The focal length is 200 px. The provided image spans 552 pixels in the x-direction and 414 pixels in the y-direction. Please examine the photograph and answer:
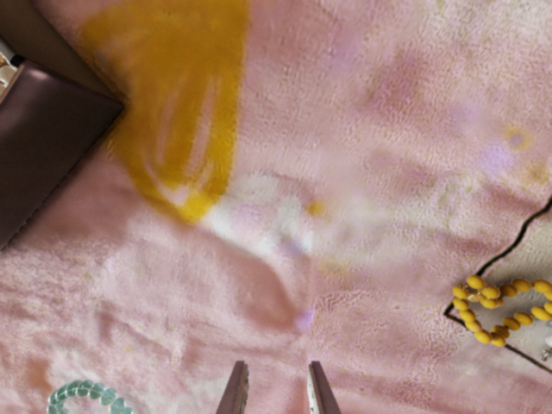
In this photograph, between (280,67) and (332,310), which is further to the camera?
(332,310)

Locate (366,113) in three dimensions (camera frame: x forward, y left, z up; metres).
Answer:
(0.109, -0.049, 0.050)

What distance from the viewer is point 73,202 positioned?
0.13m

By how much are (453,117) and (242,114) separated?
0.11 m

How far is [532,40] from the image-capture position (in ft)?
0.34

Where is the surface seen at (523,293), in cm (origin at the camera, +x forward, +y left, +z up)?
(13.7, -16.7, -5.8)

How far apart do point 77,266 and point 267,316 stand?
0.461 feet

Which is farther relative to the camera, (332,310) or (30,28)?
(332,310)

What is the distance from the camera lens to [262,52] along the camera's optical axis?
0.327 feet

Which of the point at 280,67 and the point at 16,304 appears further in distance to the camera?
the point at 16,304

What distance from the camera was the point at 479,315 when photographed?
14.1 centimetres

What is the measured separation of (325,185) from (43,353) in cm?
26.6

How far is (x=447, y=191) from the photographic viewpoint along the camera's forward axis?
0.398 ft

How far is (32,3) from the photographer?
11.2 centimetres

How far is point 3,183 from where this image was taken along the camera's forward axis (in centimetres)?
9.4

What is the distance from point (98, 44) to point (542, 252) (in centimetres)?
28.7

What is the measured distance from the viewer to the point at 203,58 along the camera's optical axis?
101 mm
